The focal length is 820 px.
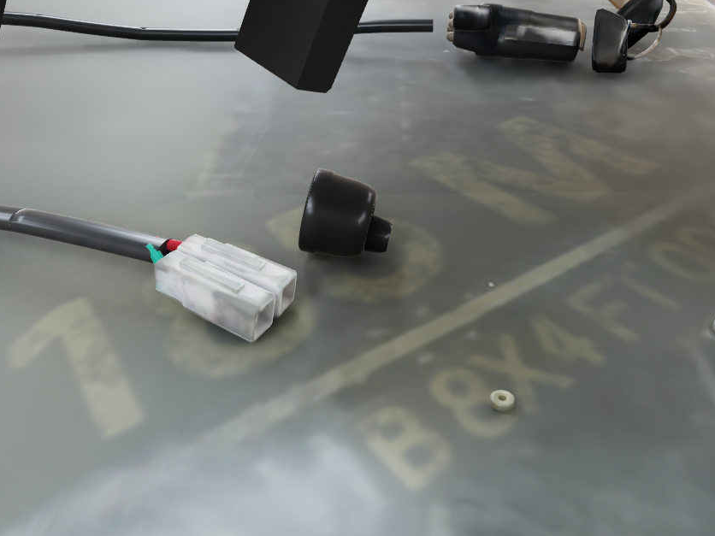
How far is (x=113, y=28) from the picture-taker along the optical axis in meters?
0.314

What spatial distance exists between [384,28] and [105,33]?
105 mm

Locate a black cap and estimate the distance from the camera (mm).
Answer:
(326, 221), 180 mm

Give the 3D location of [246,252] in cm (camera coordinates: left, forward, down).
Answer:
(2.3, 17.4, -0.3)

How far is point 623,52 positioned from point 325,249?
0.591ft

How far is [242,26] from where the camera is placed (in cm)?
12.4

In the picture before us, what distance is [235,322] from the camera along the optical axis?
0.535 ft

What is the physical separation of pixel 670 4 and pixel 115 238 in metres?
0.257

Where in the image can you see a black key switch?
[529,32]

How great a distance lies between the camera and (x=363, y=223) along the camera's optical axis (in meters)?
0.181

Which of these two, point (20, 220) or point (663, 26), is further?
point (663, 26)

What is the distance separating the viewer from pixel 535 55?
1.021 feet

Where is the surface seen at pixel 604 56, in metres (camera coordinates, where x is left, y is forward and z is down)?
(-0.094, 0.307, -0.080)

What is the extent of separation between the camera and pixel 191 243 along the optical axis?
17.4 centimetres

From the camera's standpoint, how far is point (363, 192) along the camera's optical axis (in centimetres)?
18.2

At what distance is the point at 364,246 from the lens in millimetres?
189

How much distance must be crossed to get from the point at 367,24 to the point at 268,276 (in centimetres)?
17.4

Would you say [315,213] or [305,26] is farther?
[315,213]
